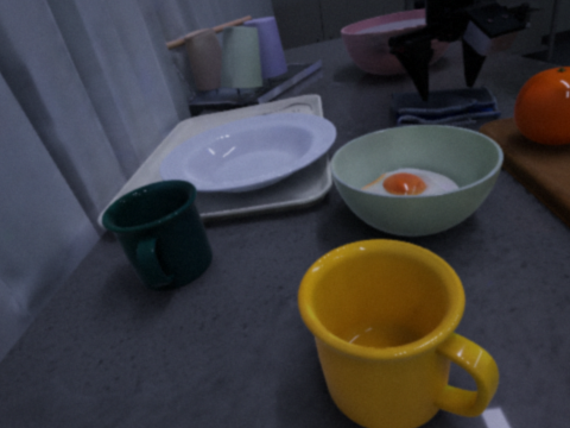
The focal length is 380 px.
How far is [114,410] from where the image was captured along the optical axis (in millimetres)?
240

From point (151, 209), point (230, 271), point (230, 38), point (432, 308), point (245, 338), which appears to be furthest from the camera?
point (230, 38)

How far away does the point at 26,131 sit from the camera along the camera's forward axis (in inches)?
15.01

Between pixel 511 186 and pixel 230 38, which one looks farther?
pixel 230 38

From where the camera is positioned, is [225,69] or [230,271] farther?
[225,69]

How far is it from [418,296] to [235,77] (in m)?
0.624

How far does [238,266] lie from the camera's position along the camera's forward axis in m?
0.338

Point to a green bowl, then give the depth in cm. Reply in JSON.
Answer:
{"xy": [450, 149], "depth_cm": 36.0}

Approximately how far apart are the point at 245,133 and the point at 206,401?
0.394 meters

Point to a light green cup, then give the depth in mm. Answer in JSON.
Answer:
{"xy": [247, 74], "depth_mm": 732}

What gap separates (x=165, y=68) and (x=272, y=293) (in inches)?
23.97

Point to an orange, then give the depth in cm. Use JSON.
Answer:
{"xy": [564, 105], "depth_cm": 33.3}

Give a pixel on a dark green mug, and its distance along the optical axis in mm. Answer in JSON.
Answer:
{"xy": [175, 241], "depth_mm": 306}

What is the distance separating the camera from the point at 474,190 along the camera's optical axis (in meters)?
0.269

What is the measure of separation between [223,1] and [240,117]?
70.6cm

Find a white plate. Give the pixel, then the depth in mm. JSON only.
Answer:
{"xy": [272, 159], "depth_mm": 497}

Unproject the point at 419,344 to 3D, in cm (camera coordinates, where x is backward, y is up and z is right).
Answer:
(-15.6, -5.3, 5.5)

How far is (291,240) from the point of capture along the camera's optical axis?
0.355 m

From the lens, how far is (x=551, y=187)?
31.9 centimetres

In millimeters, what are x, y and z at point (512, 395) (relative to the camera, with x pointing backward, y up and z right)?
(-201, -96, 120)

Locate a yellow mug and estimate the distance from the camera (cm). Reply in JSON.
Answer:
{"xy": [354, 291], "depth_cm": 23.2}

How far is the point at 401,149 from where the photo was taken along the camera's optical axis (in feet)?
1.257

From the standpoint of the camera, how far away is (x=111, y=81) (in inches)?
21.38
